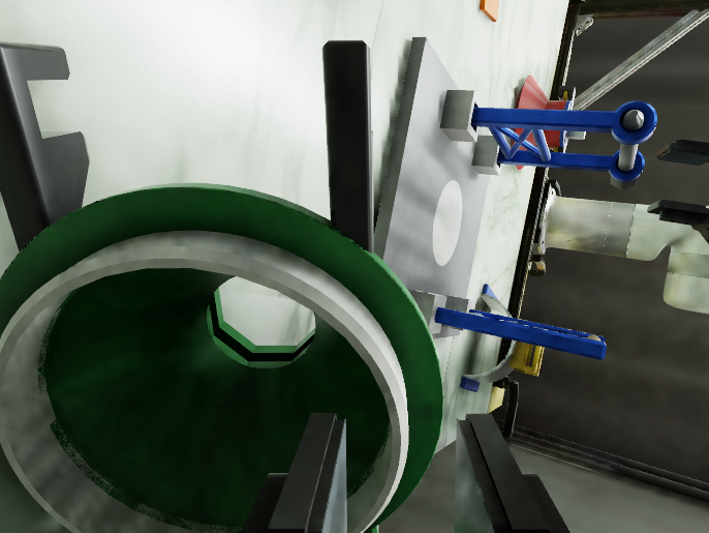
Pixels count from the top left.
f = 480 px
The up/down offset of the trestle seen at (530, 123) from the tool axis, in the end effector's frame, is 0.120 m up.
In the gripper's camera frame, the direction toward the hopper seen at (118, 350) is up.
Expressed in the hand's own frame, the displacement to the slab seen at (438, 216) is 0.039 m to the right, 0.052 m up and 0.305 m forward.
The lateral correction needed for the trestle seen at (530, 123) is to the right.
Comparing distances from the fingertips to the spot at pixel (261, 92) and to the spot at pixel (33, 413), the shorter one belongs to the spot at pixel (33, 413).
The hand-frame displacement from the fingertips to the spot at pixel (596, 157) is 0.181 m to the right, 0.103 m up and 0.335 m forward.
Depth-wise, along the approach, the trestle seen at (530, 123) lies in front of the fingers by 0.263 m.
